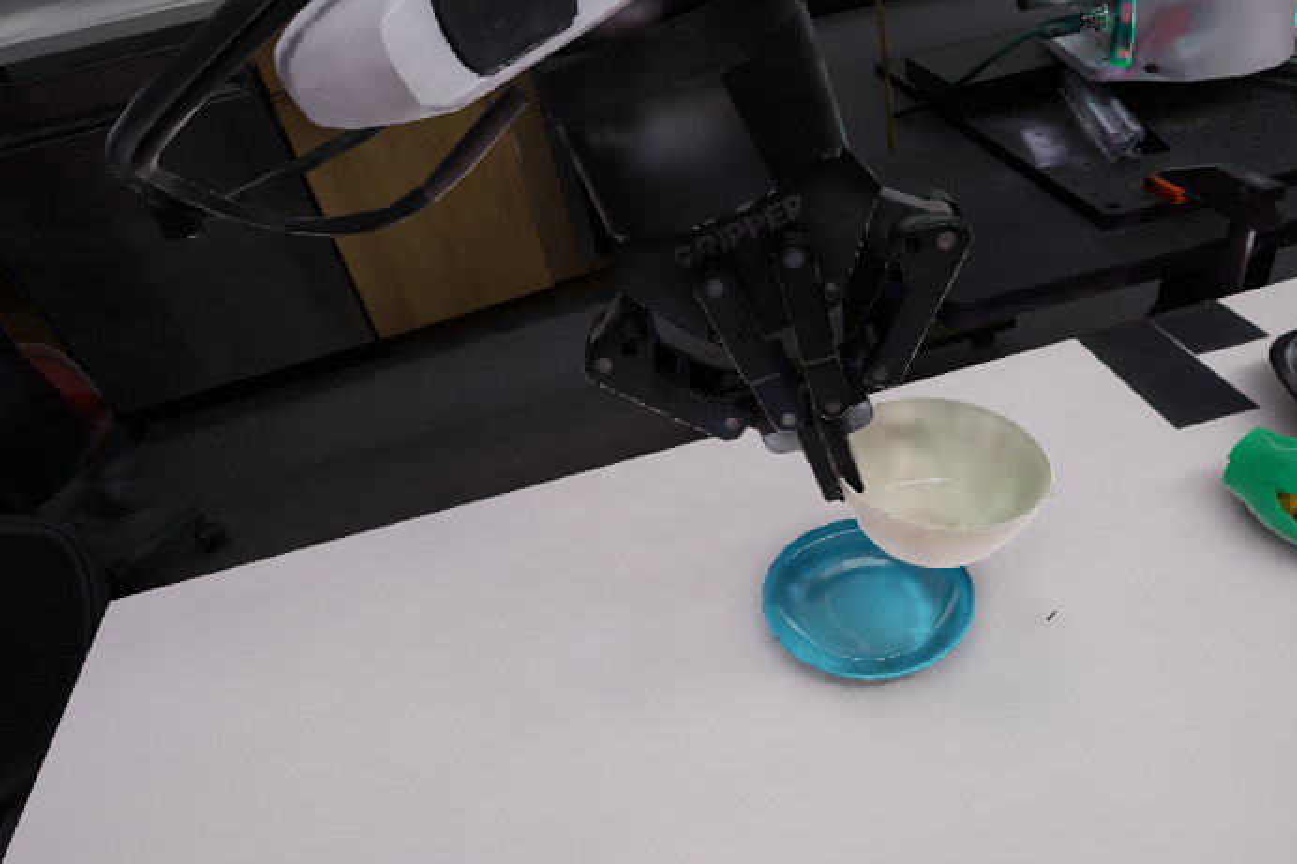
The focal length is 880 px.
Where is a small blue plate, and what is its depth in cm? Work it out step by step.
Location: (821, 585)
Endpoints: (770, 565), (957, 646)
Size in the image = √((957 − 770)² + (646 − 565)²) = 204 px
Real size ≈ 9.9 cm
Distance = focal length × real size ÷ size in the image = 880 × 9.9 ÷ 204 = 42.7 cm
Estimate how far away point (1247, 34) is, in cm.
65.8
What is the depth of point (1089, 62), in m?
0.724
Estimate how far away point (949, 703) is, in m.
0.375
